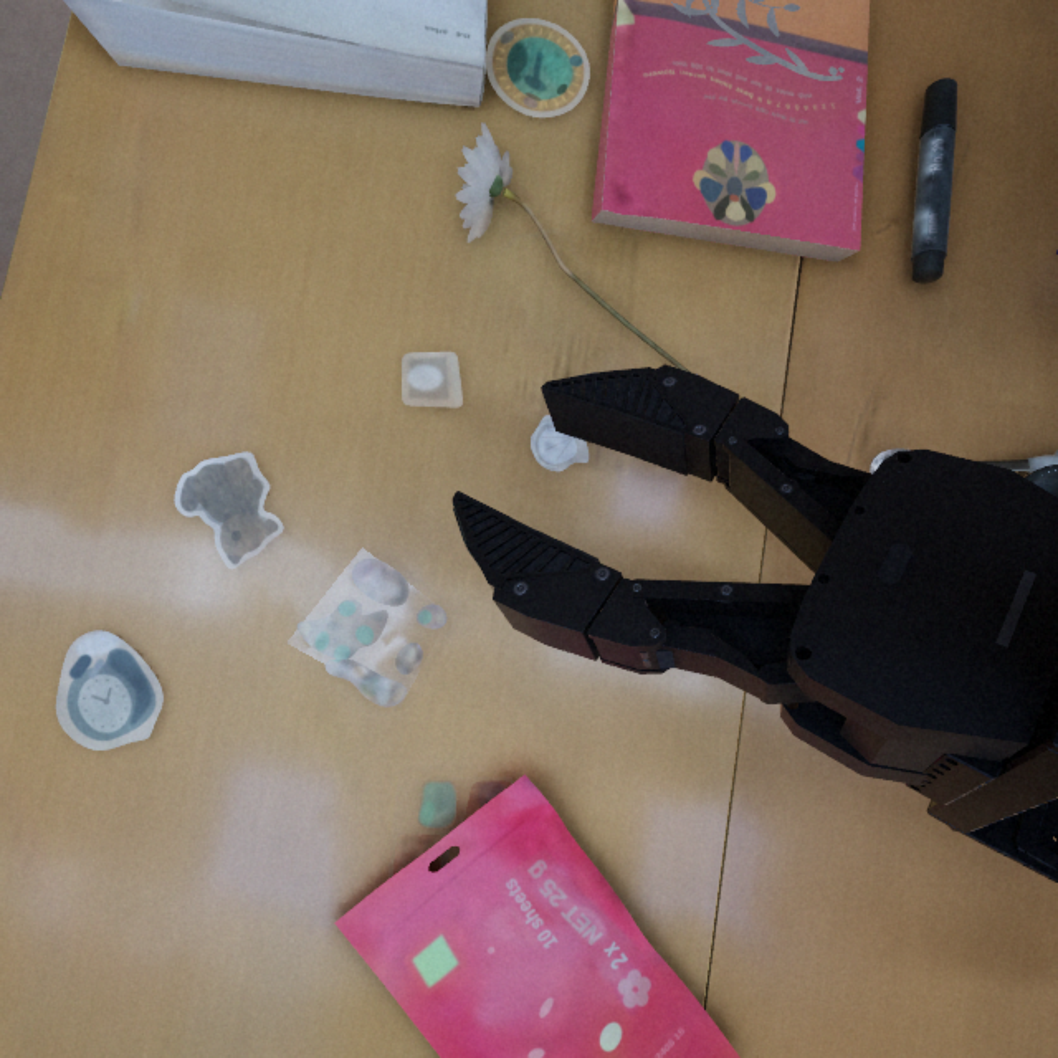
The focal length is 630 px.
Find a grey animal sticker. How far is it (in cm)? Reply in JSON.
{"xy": [220, 506], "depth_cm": 33.8}
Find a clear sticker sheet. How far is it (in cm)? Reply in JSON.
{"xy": [397, 624], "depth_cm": 34.8}
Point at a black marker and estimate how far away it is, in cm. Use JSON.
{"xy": [926, 265], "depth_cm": 39.3}
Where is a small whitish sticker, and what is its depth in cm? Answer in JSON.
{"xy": [433, 386], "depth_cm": 35.9}
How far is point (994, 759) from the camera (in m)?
0.15
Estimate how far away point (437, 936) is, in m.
0.33
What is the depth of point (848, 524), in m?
0.17
